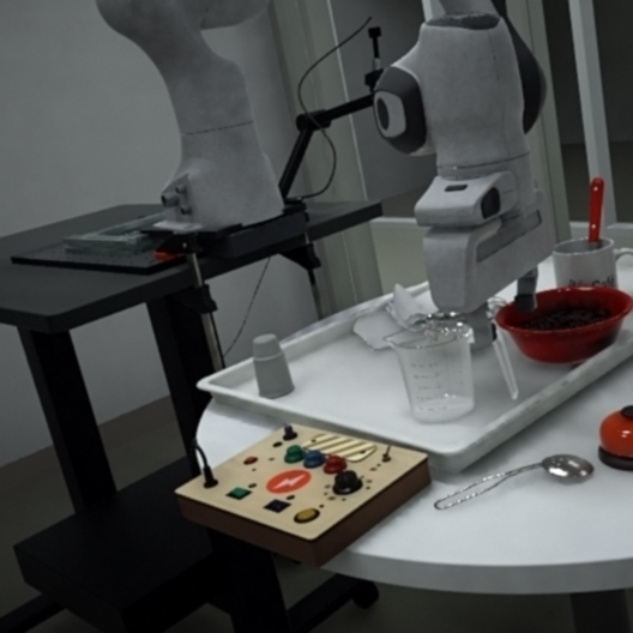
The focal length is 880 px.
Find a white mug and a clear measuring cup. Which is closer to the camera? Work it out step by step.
White mug: at (596, 265), depth ≈ 111.2 cm
Clear measuring cup: at (430, 387), depth ≈ 90.8 cm
Comparison: 90.8 < 111.2
Answer: clear measuring cup
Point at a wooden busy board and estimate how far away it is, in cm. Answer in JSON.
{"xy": [293, 469], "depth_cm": 82.2}
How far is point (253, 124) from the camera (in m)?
1.29
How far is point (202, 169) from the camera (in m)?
1.25
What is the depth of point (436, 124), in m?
0.79
